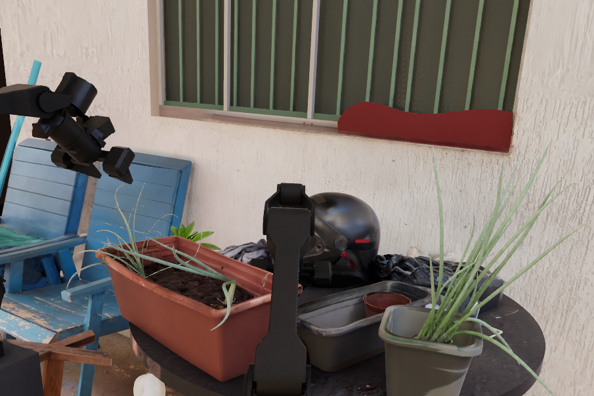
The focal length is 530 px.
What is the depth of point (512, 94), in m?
1.565
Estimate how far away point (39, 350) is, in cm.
135.8
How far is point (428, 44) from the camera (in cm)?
166.4
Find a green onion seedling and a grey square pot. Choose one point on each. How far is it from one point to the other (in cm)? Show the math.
Green onion seedling: pixel (228, 304), depth ≈ 77.5 cm
Grey square pot: pixel (415, 388), depth ≈ 87.0 cm
Difference across the image ≈ 32.0 cm
Depth difference = 87.0 - 77.5 = 9.5 cm
Total distance = √(difference across the image² + depth difference²) = √(32.0² + 9.5²) = 33.4 cm
